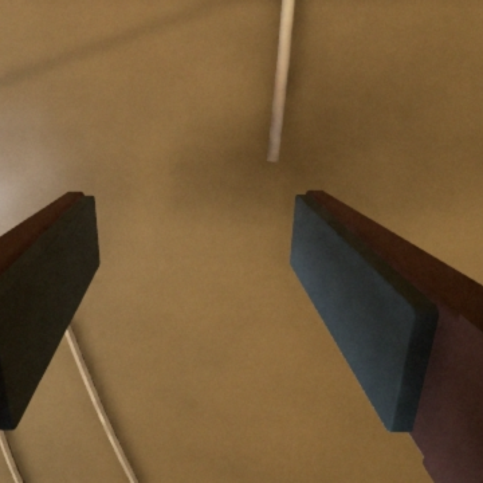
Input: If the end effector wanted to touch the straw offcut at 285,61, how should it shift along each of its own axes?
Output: Right 2.5 cm, up 4.2 cm, forward 1.9 cm.
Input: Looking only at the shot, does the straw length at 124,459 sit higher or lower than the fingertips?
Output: Lower.
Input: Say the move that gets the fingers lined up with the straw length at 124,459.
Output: Left 2.8 cm, down 11.1 cm.
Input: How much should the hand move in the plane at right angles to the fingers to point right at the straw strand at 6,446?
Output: Left 8.1 cm, down 11.2 cm.
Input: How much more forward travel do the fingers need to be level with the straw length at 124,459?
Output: 2.5 cm.
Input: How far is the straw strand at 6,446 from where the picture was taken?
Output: 18.1 cm.
